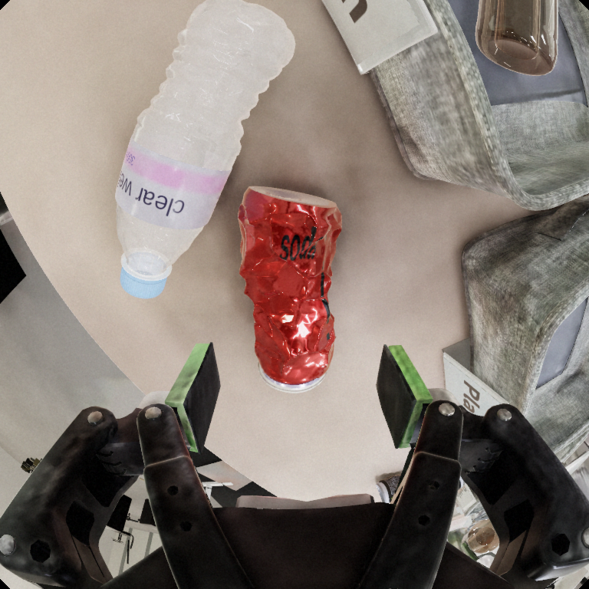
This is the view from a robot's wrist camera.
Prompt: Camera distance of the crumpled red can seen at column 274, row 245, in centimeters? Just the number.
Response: 13.0

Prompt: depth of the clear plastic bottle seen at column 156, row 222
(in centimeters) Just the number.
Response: 11.7

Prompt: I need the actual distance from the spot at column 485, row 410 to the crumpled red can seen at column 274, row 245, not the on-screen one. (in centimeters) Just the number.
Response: 21.7

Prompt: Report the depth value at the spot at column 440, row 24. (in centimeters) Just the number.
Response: 5.7

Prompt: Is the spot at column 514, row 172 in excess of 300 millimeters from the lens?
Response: no

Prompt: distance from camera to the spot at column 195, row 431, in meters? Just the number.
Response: 0.080

